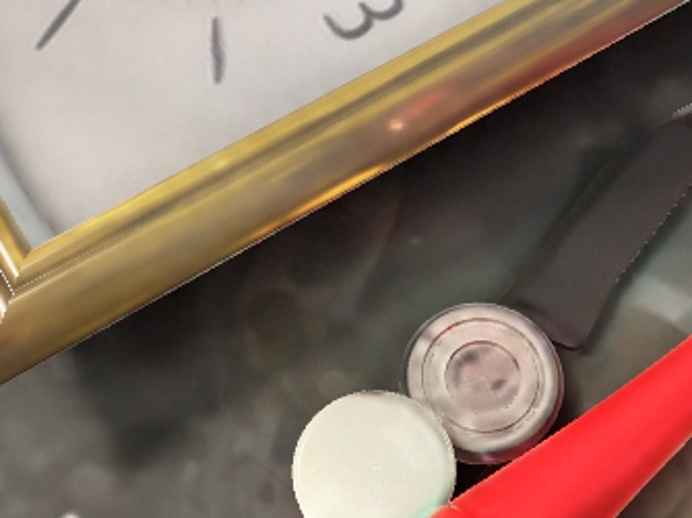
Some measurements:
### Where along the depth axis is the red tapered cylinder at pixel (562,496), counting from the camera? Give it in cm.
approximately 23.2 cm

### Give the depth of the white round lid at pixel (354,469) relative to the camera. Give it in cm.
approximately 24.5 cm

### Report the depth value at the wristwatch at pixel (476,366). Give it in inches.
approximately 10.4 in

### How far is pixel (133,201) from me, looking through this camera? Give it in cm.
approximately 24.7 cm

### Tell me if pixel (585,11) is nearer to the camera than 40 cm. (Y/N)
Y

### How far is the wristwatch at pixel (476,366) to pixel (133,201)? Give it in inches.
approximately 3.7 in

